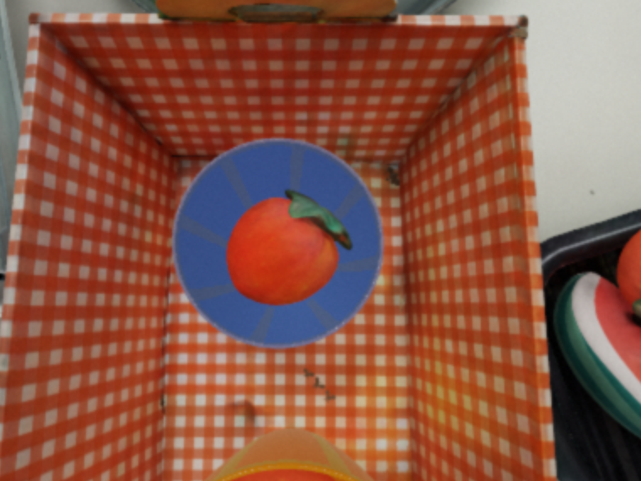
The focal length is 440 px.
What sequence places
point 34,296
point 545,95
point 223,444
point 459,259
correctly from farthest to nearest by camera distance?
point 545,95 → point 223,444 → point 459,259 → point 34,296

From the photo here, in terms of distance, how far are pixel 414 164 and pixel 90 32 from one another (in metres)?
0.156

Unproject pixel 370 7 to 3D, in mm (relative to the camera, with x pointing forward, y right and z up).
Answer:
(146, 15, 76)

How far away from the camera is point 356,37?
0.164m

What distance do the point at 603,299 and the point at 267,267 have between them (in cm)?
16.3

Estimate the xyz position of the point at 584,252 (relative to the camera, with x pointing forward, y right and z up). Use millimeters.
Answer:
(225, 127, -6)

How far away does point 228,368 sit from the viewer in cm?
22.7

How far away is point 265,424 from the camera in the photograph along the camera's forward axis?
224mm

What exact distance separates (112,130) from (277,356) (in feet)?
0.447

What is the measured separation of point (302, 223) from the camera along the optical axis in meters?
0.187

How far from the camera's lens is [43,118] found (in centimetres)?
15.0

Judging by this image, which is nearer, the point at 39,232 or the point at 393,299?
the point at 39,232

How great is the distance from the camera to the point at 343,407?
228 mm

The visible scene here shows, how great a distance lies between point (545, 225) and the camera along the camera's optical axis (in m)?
0.259

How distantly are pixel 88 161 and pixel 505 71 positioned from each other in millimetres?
164

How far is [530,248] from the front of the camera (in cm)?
15.2

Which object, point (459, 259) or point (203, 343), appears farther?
point (203, 343)
